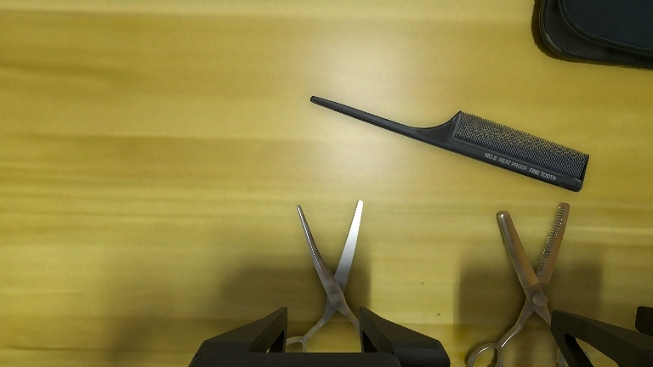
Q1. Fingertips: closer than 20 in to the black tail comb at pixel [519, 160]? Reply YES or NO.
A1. YES

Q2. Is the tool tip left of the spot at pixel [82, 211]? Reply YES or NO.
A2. NO

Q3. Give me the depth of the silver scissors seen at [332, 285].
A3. Its depth is about 9.0 in.

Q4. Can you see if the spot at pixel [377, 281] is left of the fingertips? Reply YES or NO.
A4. NO

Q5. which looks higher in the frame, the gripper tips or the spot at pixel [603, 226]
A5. In the frame, the spot at pixel [603, 226] appears higher than the gripper tips.

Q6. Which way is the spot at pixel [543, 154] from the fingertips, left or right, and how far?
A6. For the spot at pixel [543, 154]: 6.0 in to the right.

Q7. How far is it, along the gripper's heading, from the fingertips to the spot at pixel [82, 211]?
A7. It's 1.9 in.

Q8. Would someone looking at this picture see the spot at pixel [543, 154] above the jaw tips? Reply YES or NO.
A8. YES.

